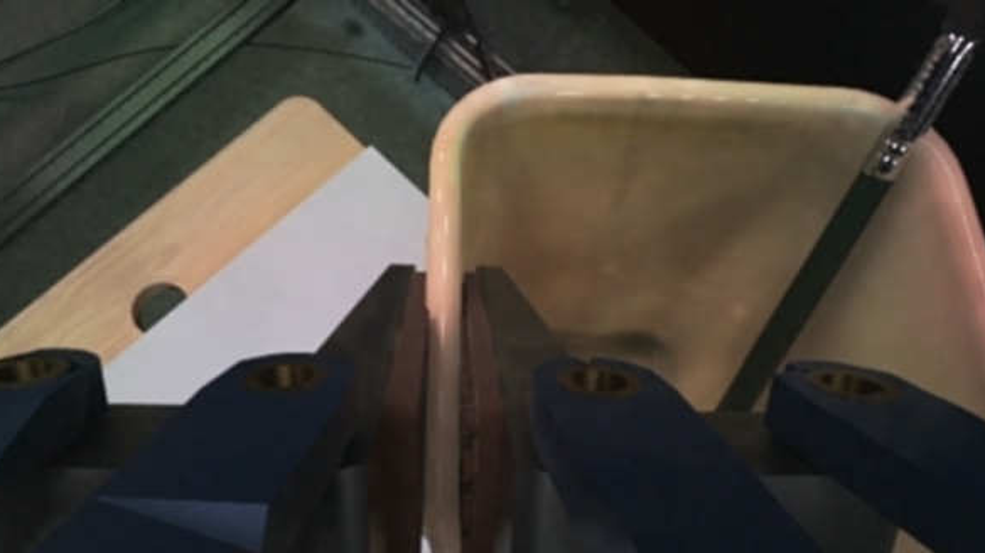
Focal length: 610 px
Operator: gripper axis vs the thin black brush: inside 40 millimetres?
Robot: No
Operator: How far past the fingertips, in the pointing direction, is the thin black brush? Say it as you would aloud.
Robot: Six millimetres
